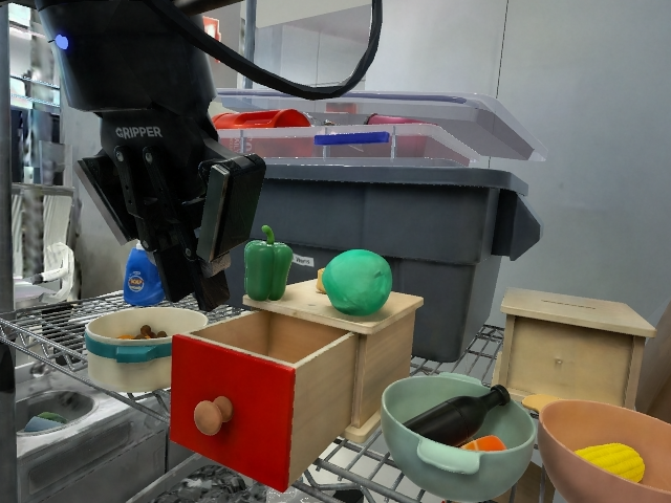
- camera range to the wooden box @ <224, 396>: 11.5 inches
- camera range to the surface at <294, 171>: 23.2 inches
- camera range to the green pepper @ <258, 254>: 14.9 inches
